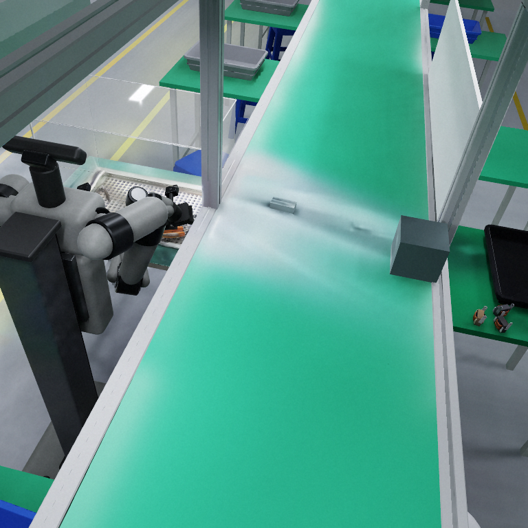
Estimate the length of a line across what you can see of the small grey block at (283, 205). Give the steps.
True size ≈ 6.5 cm
Edges: (270, 202), (295, 208)
Size in pixels = √((295 − 270)² + (208 − 202)²) = 26 px
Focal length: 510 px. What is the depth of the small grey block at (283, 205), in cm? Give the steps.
Depth = focal length × true size / size in pixels = 510 × 6.5 / 26 = 127.5 cm
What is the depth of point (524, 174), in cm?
242.2
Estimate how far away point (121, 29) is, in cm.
59.3
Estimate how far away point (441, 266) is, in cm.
109.5
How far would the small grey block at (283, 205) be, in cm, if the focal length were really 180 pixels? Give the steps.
Depth = focal length × true size / size in pixels = 180 × 6.5 / 26 = 45.0 cm
